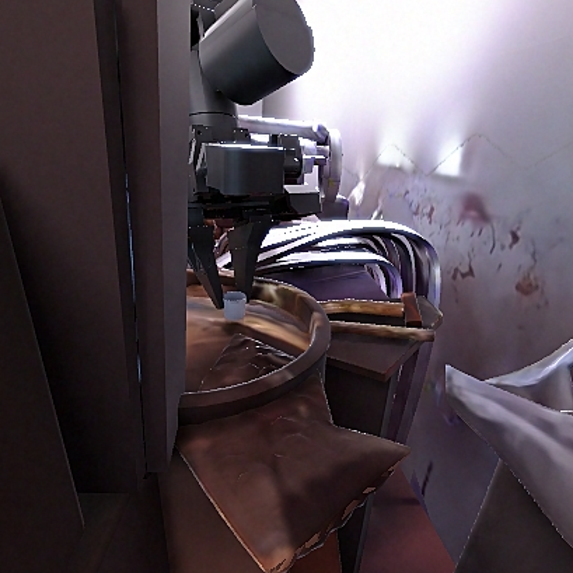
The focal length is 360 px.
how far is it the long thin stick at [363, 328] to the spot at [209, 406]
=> 24.4 centimeters
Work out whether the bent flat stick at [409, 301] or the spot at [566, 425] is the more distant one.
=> the bent flat stick at [409, 301]
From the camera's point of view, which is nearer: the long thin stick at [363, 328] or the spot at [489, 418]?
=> the spot at [489, 418]
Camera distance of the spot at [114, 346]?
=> 12.9 centimeters
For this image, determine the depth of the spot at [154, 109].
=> 10.2 centimeters
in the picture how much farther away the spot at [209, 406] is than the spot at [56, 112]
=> 10.6 centimeters
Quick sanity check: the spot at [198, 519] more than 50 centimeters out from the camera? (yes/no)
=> no
